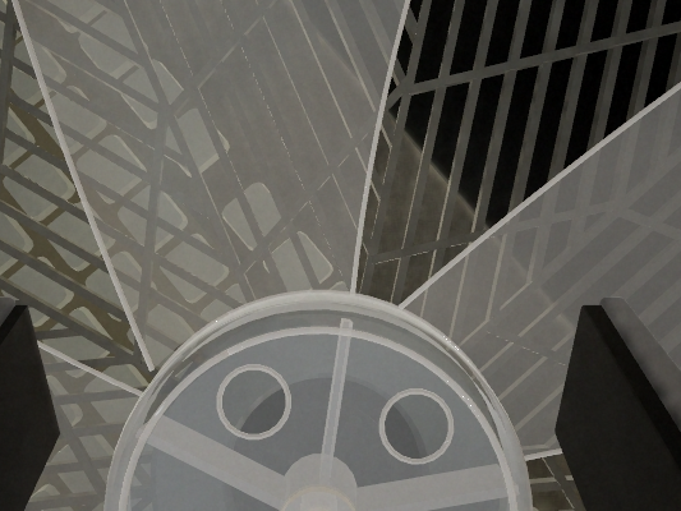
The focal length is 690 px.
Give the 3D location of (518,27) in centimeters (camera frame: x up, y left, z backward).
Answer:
(6.2, -4.8, -18.8)

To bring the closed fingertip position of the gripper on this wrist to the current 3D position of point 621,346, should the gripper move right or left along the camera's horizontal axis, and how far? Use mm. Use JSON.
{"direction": "right", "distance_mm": 47}

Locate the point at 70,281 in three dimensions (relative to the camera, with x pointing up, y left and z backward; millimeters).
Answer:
(-7, 72, -183)

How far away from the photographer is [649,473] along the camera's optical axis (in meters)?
0.090

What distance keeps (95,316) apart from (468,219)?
110 millimetres

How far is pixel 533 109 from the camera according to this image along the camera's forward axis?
0.187m

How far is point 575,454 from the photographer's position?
116mm

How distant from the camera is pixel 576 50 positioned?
18.7 cm

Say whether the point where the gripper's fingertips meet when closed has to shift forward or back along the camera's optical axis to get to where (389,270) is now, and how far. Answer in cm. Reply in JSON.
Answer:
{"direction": "forward", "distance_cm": 7.8}

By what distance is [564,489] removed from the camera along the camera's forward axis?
18.2cm

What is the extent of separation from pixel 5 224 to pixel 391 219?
109 millimetres

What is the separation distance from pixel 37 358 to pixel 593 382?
0.297ft

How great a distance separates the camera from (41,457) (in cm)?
11.7

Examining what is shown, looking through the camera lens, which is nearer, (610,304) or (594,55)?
(610,304)

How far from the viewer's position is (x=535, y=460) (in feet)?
0.639

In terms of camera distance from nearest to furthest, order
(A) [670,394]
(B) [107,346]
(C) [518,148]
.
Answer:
(A) [670,394], (B) [107,346], (C) [518,148]

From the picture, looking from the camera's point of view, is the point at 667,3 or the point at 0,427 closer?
the point at 0,427

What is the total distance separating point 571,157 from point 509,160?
0.019 meters

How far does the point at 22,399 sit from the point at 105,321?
8.7cm

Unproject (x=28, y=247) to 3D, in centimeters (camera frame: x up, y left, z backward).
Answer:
(0.2, 8.8, -19.4)

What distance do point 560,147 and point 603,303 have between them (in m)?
0.085

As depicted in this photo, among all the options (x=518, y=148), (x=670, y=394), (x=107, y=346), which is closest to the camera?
(x=670, y=394)

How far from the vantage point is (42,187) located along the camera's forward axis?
0.607 feet

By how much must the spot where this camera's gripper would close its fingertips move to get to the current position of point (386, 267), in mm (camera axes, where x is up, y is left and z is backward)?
(16, -19, -78)

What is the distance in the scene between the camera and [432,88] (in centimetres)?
18.7

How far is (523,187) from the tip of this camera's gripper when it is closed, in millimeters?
95

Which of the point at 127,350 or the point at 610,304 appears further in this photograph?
the point at 127,350
